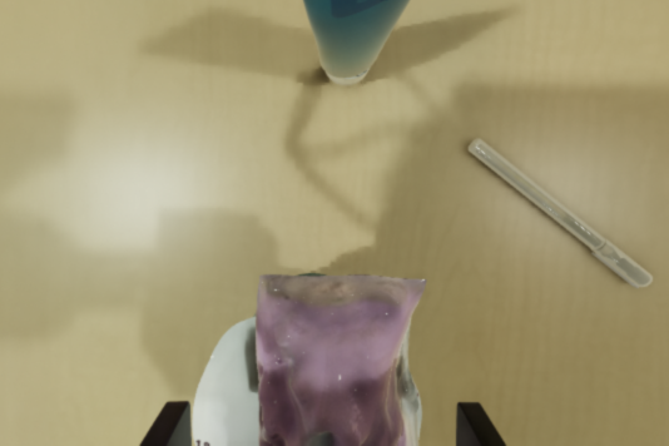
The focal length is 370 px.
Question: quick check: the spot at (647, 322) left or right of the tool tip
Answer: Pretty sure it's right.

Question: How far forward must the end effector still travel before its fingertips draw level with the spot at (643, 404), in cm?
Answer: I'd say 10.6 cm.

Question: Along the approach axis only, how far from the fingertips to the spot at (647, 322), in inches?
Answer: Roughly 4.2 in.

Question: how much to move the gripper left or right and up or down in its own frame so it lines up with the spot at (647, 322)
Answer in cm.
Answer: It's 21.3 cm to the right and 2.0 cm down.

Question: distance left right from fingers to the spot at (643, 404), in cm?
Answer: It's 21.2 cm to the right.

